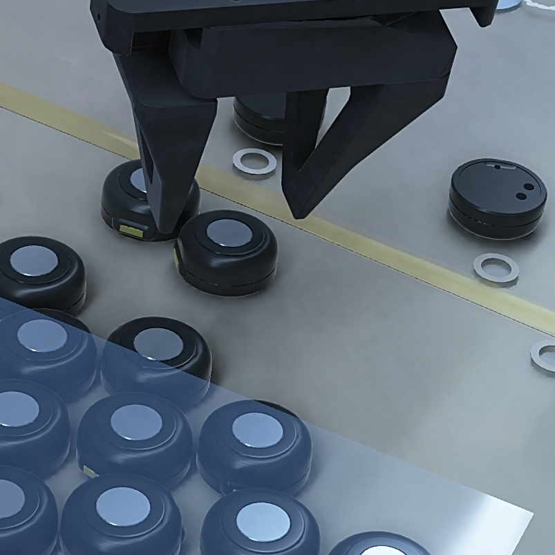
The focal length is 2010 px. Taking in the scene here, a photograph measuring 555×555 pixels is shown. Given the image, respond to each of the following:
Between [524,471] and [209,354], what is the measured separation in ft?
0.294

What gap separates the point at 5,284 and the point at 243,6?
0.399ft

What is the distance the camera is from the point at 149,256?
1.929ft

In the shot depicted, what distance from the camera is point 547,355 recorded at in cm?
57.2

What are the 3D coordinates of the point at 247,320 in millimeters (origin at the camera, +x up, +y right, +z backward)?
(-12, -8, -570)

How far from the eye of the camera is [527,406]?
0.554 metres

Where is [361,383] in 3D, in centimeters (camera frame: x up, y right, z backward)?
(-2.9, 2.3, -55.4)

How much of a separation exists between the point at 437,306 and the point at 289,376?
2.24 inches

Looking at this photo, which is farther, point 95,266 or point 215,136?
point 215,136

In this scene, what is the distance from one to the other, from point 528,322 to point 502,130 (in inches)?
3.94

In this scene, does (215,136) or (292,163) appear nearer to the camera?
(292,163)

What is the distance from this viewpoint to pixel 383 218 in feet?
2.019

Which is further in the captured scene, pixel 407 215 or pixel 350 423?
pixel 407 215

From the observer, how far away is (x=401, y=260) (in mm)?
599

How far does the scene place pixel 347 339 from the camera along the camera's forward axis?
0.568 metres

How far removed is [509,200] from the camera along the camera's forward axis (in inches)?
23.96

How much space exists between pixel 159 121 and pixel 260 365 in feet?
0.302

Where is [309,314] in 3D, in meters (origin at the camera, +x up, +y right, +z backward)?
(-0.010, 0.009, -0.575)

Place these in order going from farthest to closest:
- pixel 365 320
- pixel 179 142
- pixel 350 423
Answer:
pixel 365 320 > pixel 350 423 > pixel 179 142

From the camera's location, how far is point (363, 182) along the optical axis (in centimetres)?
62.9

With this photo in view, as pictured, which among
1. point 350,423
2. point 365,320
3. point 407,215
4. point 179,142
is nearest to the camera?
point 179,142

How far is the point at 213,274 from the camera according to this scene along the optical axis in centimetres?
57.1

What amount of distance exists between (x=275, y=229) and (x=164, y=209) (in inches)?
2.64
